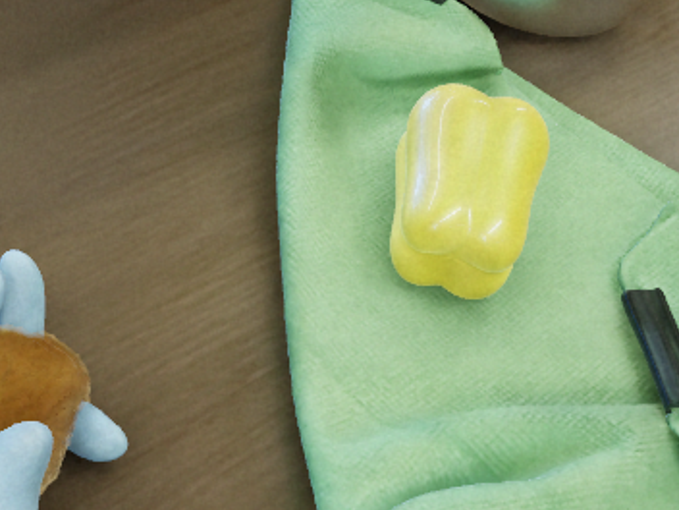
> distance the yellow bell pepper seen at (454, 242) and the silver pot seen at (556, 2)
I get 5.9 inches.
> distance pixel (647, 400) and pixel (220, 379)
I get 5.0 inches.
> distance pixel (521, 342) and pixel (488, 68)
I get 4.5 inches.
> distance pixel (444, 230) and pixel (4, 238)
I get 5.1 inches.
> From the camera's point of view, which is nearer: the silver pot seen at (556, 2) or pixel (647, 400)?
Closer: pixel (647, 400)
